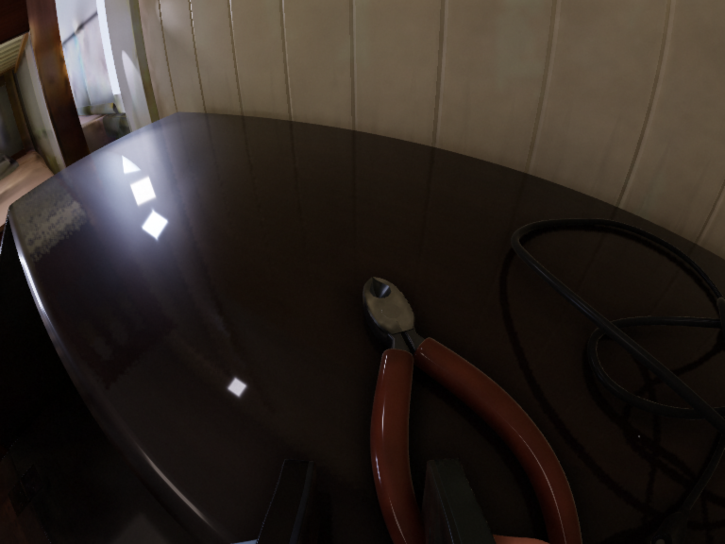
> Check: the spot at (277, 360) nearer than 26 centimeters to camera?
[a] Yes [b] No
[a]
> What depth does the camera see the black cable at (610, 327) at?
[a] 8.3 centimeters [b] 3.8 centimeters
[a]
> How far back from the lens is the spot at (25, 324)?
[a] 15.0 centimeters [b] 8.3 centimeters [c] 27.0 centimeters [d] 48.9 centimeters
[c]
